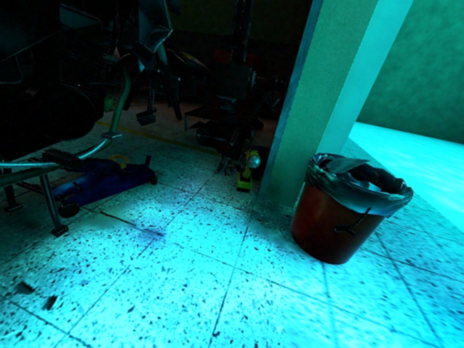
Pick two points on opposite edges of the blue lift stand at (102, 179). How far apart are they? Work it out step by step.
Physical size ≈ 17.4 cm
Opposite edges: (94, 158), (109, 196)
Apparent size = √((109 - 94)² + (196 - 158)²) = 41 px
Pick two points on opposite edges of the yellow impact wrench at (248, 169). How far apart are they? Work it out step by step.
Physical size ≈ 25.7 cm
Opposite edges: (241, 191), (256, 147)
Apparent size = √((256 - 241)² + (191 - 147)²) = 46 px
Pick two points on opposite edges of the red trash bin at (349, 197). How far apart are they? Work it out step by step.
Physical size ≈ 39.7 cm
Opposite edges: (336, 264), (365, 159)
Apparent size = √((365 - 336)² + (264 - 159)²) = 109 px
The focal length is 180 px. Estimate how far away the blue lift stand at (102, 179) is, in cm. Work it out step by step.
Distance = focal length · physical size / apparent size = 180 · 17.4 / 41 = 76.4 cm
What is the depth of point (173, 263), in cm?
57.8
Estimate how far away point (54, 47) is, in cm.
50.7
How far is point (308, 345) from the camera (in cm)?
44.8
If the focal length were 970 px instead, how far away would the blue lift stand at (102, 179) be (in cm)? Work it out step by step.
Distance = focal length · physical size / apparent size = 970 · 17.4 / 41 = 411.7 cm
